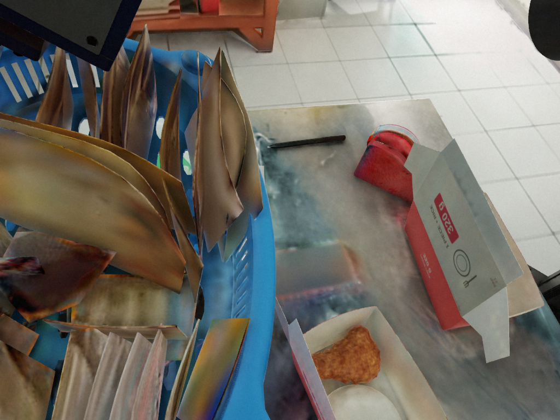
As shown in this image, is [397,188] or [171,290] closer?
[171,290]

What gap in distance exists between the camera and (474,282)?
0.44 metres

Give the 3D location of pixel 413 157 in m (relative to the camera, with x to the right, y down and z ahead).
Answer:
(0.184, -0.073, 0.546)

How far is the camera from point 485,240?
0.41 metres

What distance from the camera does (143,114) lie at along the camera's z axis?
0.24 m

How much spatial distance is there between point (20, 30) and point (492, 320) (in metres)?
0.46

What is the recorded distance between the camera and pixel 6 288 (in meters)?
0.18

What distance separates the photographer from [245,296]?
0.615ft

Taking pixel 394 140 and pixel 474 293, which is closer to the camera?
pixel 474 293

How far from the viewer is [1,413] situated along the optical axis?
15.2 cm

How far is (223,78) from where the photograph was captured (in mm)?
229

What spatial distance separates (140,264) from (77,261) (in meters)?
0.03

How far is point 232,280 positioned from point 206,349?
0.146 feet

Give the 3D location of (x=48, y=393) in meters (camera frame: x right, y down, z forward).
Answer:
(-0.101, 0.080, 0.173)

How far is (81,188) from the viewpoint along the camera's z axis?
6.88 inches

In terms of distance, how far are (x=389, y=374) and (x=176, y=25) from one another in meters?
1.90

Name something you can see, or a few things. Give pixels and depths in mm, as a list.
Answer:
- brown sauce packet (137, 112): 231 mm
- red white food box (486, 292): 419 mm

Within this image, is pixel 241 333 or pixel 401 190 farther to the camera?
pixel 401 190
